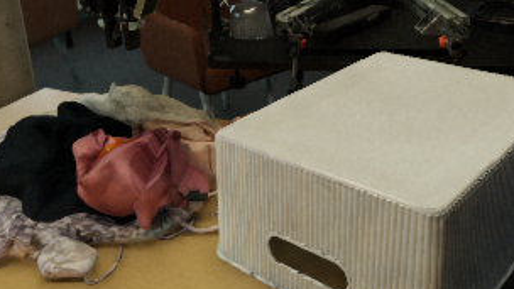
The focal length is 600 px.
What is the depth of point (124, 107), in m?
0.89
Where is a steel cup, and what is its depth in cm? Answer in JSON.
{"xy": [252, 22], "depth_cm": 115.7}
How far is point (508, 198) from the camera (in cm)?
62.7
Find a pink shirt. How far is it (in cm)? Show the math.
Location: (109, 169)
Edge pixels: (140, 133), (142, 227)
Span in pixels = sqrt((142 - 140)**2 + (227 - 133)**2) = 94 px
Physical span ~ 12.3 cm
Distance = focal length * physical span / span in pixels = 600 * 12.3 / 94 = 78.5 cm
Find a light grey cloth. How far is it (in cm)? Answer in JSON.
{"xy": [124, 98], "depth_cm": 88.8}
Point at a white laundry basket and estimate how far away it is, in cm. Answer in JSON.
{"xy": [352, 156], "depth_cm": 62.2}
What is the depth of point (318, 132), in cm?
68.5
